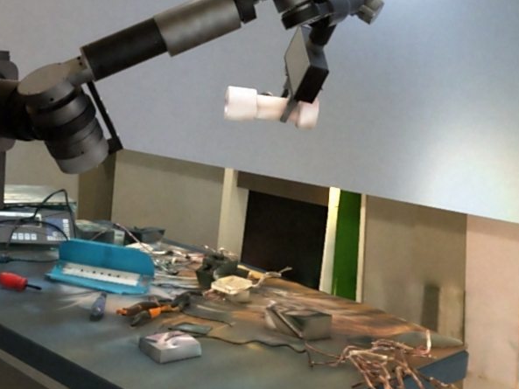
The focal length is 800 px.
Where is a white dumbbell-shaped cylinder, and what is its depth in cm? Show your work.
Pixel: (263, 107)
Endpoints: (224, 102), (284, 109)
Apparent size = sqrt((284 - 224)**2 + (109 - 102)**2) = 60 px
True size ~ 12.9 cm
Depth = focal length * true size / apparent size = 800 * 12.9 / 60 = 172.0 cm
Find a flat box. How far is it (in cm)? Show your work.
Pixel: (179, 344)
Endpoints: (142, 351), (197, 341)
Apparent size = sqrt((197 - 142)**2 + (351 - 341)**2) = 56 px
True size ~ 8.8 cm
Depth = focal length * true size / apparent size = 800 * 8.8 / 56 = 125.7 cm
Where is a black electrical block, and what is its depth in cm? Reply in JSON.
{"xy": [218, 269], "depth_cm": 166.3}
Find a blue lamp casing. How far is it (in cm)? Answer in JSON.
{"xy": [111, 271], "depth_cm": 166.0}
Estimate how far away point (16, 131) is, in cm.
123.2
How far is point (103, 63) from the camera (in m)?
1.145
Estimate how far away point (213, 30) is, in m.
1.163
